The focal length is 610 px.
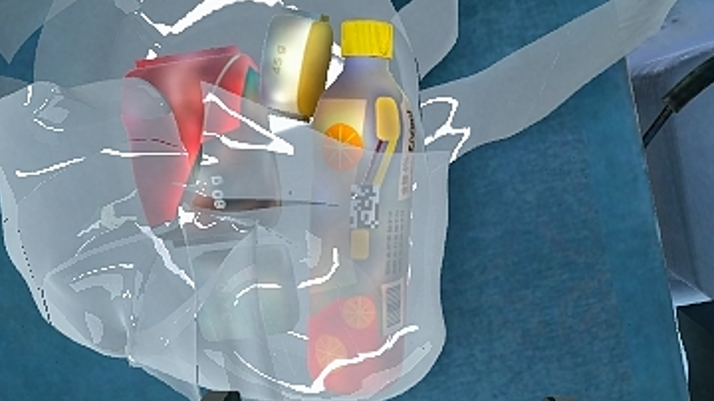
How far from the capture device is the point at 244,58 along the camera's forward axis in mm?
362

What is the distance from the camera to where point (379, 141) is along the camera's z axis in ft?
1.116

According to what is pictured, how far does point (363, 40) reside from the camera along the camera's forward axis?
13.71 inches

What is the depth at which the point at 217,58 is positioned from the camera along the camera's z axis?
355mm

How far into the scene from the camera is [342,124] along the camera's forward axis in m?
0.341

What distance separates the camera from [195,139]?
34.5cm

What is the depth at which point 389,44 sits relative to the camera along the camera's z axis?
35.6cm
